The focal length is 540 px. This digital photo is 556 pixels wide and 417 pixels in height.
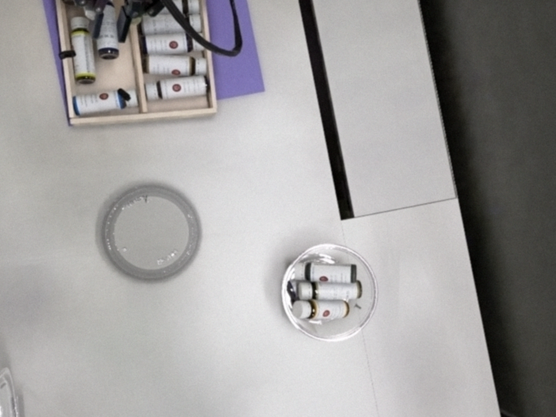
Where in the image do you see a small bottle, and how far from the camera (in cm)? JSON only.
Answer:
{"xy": [82, 37], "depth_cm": 66.2}

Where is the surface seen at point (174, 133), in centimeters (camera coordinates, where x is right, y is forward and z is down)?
(-13.5, 70.0, -9.8)

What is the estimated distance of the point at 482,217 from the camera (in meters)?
0.768

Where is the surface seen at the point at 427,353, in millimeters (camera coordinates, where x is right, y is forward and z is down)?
(206, 737, 200)

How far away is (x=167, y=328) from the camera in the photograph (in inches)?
26.83

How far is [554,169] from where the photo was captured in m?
0.605

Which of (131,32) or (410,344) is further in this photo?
(410,344)

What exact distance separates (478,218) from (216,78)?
1.374 feet

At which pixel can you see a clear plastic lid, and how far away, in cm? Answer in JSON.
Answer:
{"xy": [148, 242], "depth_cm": 68.2}

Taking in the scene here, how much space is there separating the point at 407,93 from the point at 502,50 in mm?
137

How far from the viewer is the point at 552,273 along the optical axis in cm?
64.0

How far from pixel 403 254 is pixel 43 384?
19.48 inches

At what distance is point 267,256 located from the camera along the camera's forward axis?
709mm

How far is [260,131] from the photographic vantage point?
0.719 metres

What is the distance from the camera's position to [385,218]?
0.740 m

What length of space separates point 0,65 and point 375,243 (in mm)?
534

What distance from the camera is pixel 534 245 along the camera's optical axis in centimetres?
66.3

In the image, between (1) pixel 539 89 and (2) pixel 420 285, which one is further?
(2) pixel 420 285

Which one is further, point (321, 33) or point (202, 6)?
point (321, 33)
